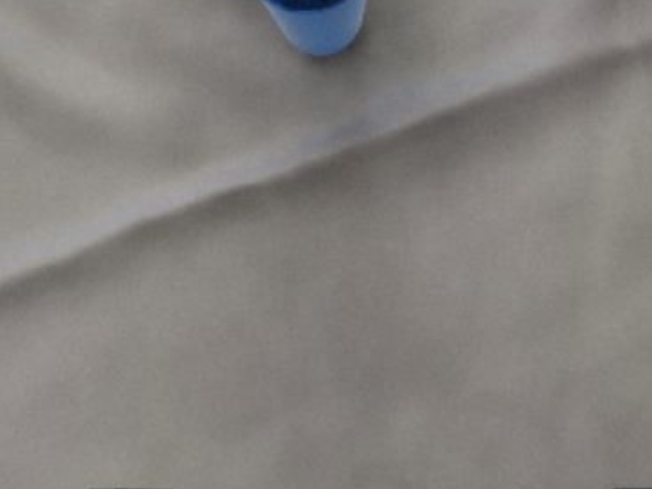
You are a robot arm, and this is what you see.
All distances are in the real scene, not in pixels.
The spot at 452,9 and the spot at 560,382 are 0.230 m apart.
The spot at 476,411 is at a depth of 0.365 m.
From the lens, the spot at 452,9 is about 0.372 m away.
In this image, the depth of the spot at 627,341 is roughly 0.358 m.
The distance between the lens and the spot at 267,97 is 0.379 m.
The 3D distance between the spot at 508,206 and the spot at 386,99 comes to 0.097 m.
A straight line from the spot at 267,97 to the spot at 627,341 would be 0.257 m long.
